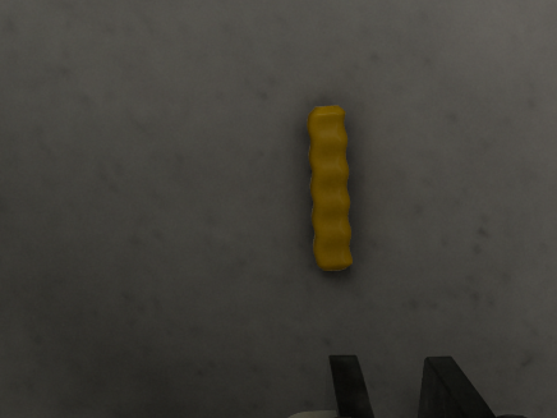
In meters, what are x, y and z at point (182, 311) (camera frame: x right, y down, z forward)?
(-0.032, 0.034, 0.219)

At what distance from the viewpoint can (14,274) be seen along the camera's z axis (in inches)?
8.61

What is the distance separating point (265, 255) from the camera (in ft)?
0.703

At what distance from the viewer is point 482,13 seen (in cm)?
19.7

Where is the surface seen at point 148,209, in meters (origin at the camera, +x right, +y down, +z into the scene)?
(-0.042, 0.000, 0.213)

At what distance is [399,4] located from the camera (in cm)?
19.8

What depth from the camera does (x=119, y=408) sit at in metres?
0.227

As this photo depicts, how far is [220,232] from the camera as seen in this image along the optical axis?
213 millimetres

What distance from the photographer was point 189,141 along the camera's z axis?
20.8cm

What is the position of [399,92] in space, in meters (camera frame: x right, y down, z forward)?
(0.037, -0.036, 0.203)

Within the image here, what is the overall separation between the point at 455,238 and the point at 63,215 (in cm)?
12.9

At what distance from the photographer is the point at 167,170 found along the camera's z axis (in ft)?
0.689

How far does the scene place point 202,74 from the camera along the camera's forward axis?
204 mm

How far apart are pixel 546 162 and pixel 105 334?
0.518 ft
